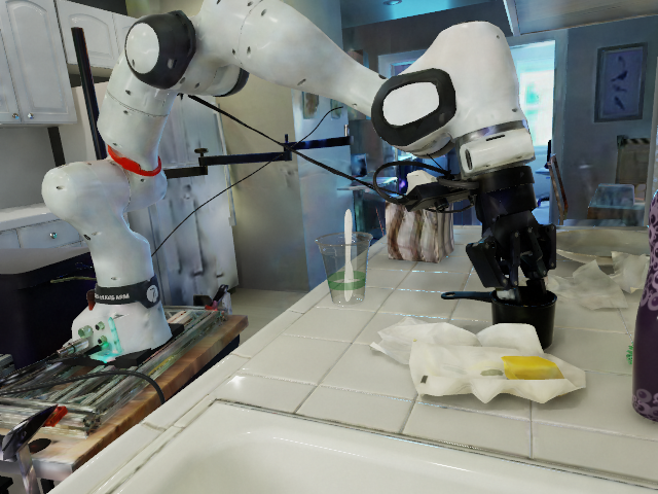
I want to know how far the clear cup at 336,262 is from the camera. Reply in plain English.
From the lens, the clear cup at 336,262 is about 71.1 centimetres away.

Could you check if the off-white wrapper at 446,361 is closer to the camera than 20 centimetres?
nope

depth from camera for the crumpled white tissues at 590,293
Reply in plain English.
The crumpled white tissues at 590,293 is at a depth of 69.1 centimetres.

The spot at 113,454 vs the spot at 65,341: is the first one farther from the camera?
nope

